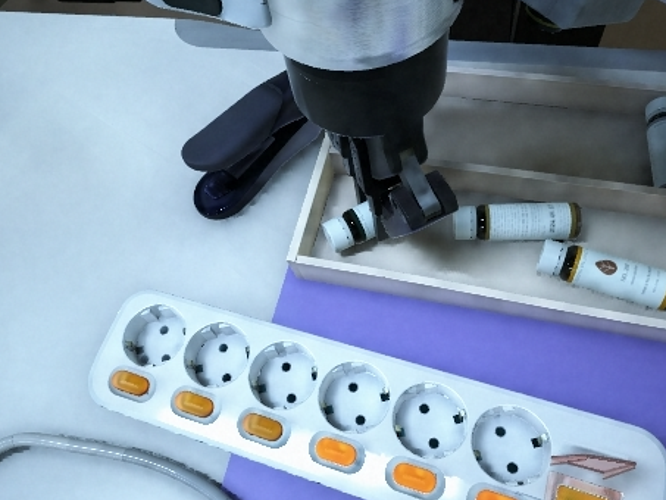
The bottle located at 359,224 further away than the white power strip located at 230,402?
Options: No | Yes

Yes

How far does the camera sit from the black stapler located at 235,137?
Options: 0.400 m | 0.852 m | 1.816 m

0.400 m

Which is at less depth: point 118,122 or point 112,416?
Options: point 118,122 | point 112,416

point 112,416

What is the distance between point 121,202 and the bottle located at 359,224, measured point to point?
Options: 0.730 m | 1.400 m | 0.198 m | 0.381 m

0.198 m

